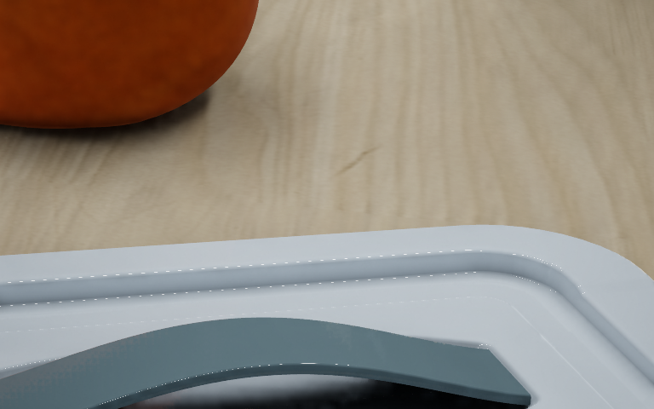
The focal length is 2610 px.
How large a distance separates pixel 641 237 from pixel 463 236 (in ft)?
0.190

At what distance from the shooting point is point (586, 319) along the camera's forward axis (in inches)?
24.42

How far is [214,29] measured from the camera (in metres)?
0.708

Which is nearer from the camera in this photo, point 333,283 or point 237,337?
point 237,337

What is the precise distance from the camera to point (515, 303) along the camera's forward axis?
0.624 metres

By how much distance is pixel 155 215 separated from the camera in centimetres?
66.9

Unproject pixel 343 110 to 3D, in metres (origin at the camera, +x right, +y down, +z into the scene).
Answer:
(0.005, -0.027, 0.755)

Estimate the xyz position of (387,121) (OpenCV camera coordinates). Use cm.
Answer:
(1.7, -2.4, 74.9)

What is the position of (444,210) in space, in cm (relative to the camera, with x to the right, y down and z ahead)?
(3.1, 0.1, 68.8)

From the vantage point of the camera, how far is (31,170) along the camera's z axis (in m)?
0.692

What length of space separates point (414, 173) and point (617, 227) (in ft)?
0.199

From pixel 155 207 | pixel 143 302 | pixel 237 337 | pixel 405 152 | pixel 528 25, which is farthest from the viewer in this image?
pixel 528 25

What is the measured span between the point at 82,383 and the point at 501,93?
0.271 meters

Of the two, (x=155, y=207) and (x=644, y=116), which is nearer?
(x=155, y=207)

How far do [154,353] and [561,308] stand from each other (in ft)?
0.404

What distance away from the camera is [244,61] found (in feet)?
2.588

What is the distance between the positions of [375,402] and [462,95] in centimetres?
22.7

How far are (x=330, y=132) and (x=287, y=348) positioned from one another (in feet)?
0.640

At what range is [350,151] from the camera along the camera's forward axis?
2.374 ft

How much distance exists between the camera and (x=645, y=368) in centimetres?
59.3

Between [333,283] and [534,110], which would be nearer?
[333,283]

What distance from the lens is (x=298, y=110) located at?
752 mm

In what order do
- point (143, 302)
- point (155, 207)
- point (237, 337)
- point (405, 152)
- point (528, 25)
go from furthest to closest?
point (528, 25) → point (405, 152) → point (155, 207) → point (143, 302) → point (237, 337)
